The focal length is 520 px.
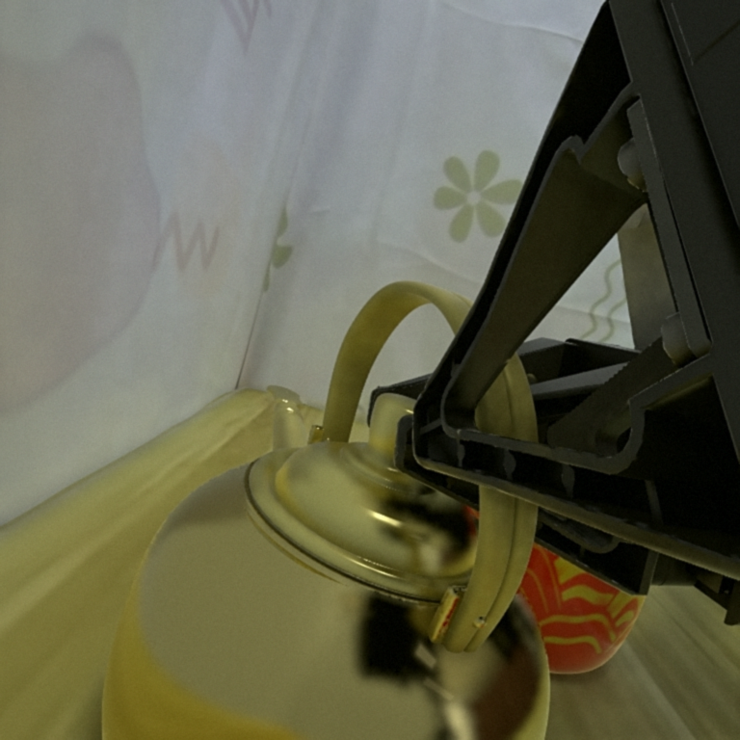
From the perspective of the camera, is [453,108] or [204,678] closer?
[204,678]

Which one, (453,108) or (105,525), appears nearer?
(105,525)

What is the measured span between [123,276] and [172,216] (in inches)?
2.63

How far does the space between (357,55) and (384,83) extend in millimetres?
40

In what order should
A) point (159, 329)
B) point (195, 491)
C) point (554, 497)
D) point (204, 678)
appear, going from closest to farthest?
point (554, 497) < point (204, 678) < point (195, 491) < point (159, 329)

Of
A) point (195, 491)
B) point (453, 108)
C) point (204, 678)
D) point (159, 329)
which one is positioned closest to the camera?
point (204, 678)

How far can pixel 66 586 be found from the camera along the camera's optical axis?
0.765 feet

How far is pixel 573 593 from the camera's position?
0.260m

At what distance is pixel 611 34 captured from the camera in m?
0.061

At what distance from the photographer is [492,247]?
2.040 feet

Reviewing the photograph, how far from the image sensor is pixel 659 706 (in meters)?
0.279

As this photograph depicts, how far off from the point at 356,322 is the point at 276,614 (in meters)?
0.105

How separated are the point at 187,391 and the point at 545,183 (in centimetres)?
46.0

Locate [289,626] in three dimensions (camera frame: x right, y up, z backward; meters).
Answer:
(-0.018, -0.056, -0.114)

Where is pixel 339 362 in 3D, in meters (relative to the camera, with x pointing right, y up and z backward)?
(-0.011, 0.003, -0.198)

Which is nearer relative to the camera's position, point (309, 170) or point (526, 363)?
point (526, 363)

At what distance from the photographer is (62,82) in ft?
0.668

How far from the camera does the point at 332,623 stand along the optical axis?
0.377 ft

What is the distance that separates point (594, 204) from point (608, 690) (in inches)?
11.79

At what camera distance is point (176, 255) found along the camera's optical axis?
1.238ft

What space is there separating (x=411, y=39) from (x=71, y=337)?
50.6cm

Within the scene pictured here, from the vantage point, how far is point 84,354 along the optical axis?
11.39 inches

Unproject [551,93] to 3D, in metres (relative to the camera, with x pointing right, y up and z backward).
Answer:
(0.198, 0.301, -0.572)
